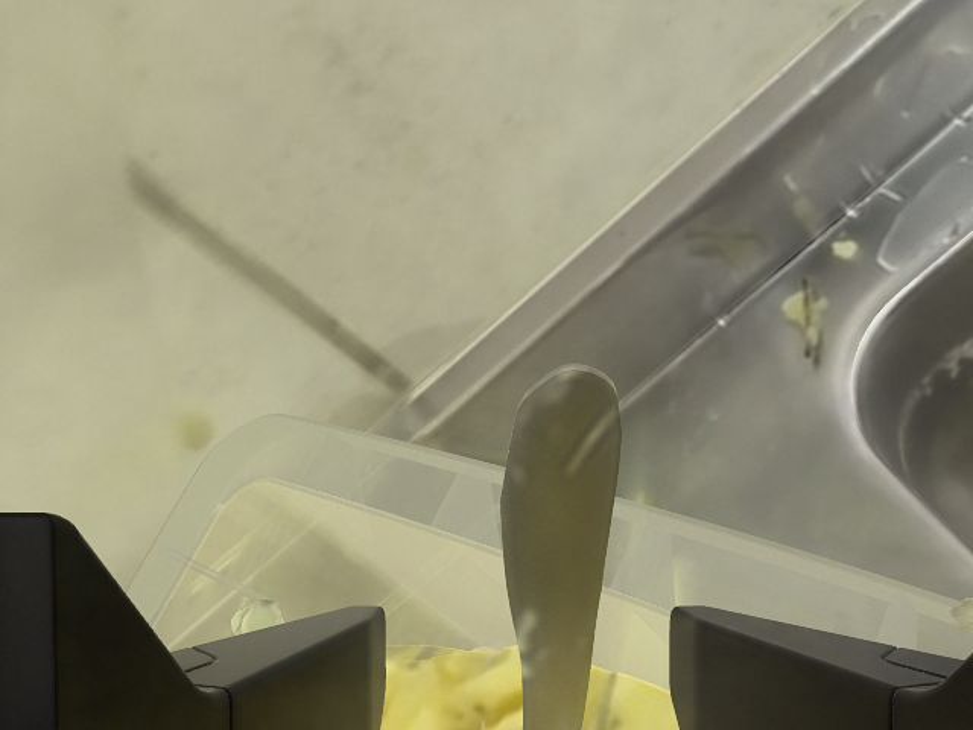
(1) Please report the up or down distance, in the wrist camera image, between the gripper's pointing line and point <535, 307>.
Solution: up: 46 mm
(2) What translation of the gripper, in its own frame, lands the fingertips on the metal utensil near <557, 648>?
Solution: right: 7 mm, down: 16 mm, forward: 48 mm
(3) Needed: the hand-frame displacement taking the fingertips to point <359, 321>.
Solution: left: 52 mm, up: 41 mm, forward: 245 mm
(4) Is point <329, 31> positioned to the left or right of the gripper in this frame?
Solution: left
